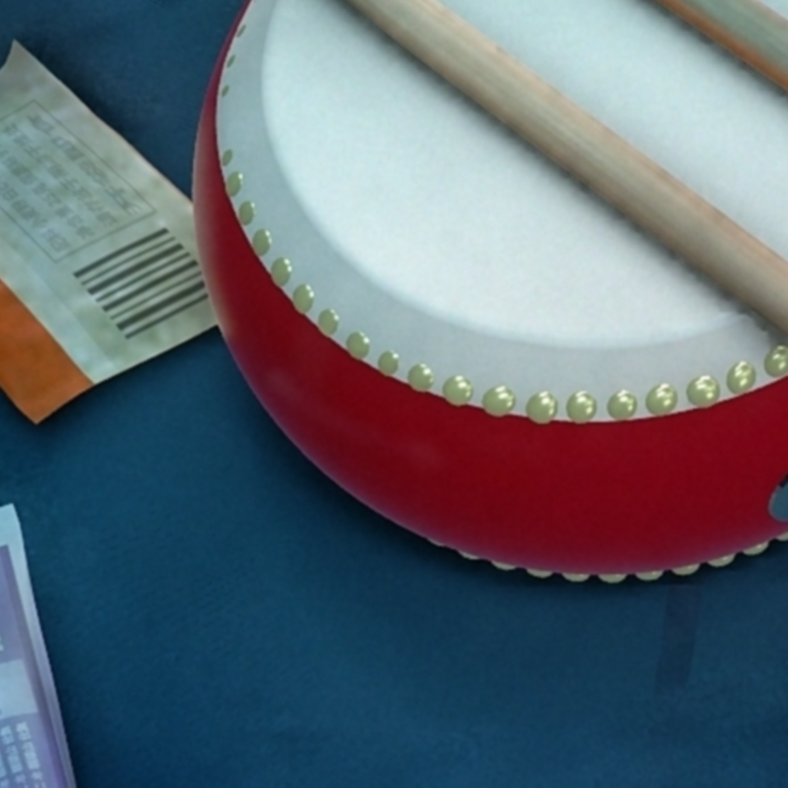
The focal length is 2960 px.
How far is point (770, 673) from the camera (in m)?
0.850
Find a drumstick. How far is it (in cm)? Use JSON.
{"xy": [682, 219], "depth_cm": 76.2}
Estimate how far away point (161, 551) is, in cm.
87.8
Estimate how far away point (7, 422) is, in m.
0.903
